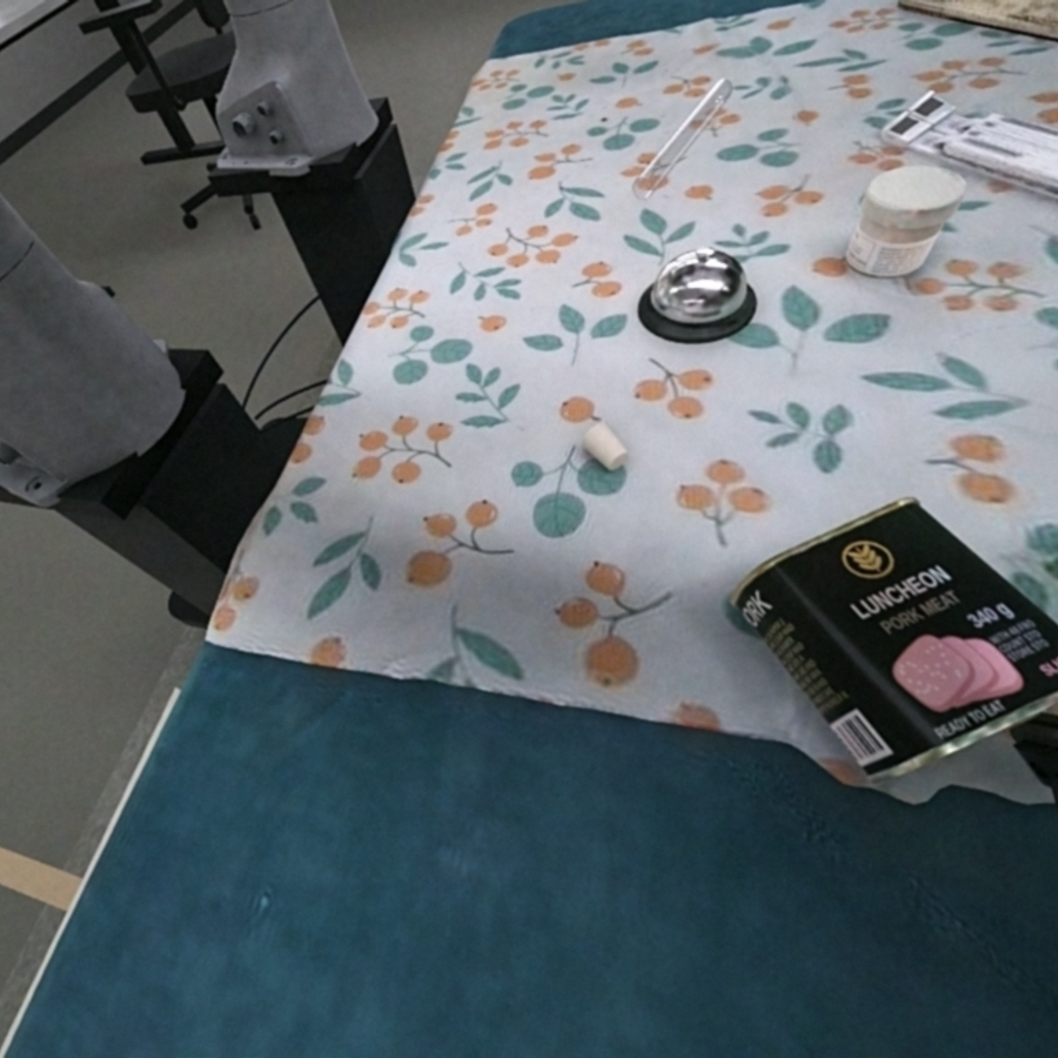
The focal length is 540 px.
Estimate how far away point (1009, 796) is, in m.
0.226
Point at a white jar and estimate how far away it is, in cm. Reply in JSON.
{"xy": [874, 241], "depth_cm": 38.1}
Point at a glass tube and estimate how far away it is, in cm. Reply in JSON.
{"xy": [646, 178], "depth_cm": 49.7}
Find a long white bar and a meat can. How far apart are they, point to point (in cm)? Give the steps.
Long white bar: pixel (934, 124), depth ≈ 46.6 cm
Meat can: pixel (947, 645), depth ≈ 21.7 cm
Difference in the image plane ≈ 45.1 cm
Depth difference = 46.6 - 21.7 = 24.9 cm
Straight-line distance = √(difference in the image plane² + depth difference²) = √(45.1² + 24.9²) = 51.5 cm
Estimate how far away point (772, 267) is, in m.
0.425
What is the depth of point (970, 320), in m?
0.359
